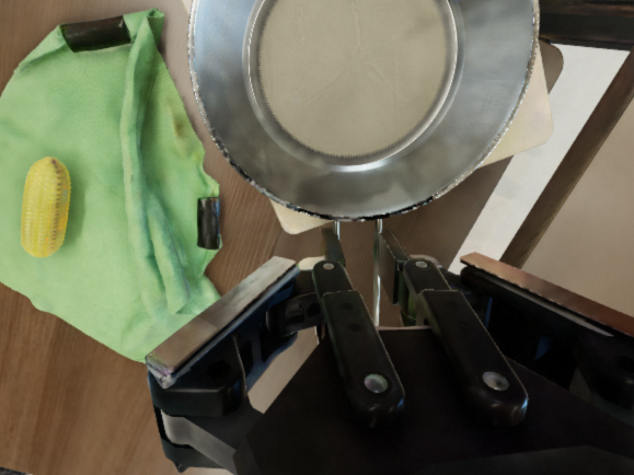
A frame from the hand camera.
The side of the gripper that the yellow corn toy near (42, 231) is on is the left.
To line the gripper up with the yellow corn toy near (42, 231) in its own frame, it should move 23.7 centimetres left and 3.8 centimetres down.
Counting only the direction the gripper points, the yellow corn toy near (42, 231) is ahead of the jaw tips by 9.8 centimetres.
